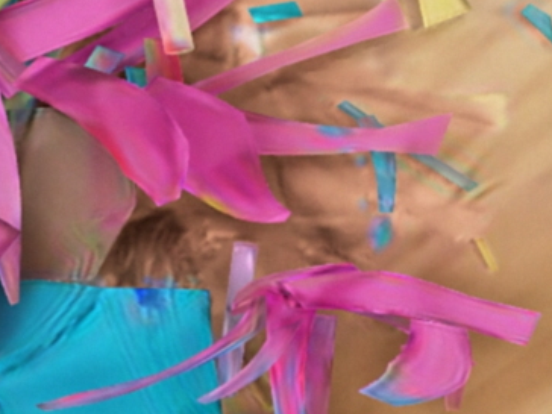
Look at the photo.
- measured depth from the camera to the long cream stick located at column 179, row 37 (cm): 11
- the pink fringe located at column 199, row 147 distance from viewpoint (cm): 13
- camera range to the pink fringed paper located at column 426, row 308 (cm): 11
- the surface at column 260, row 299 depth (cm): 12
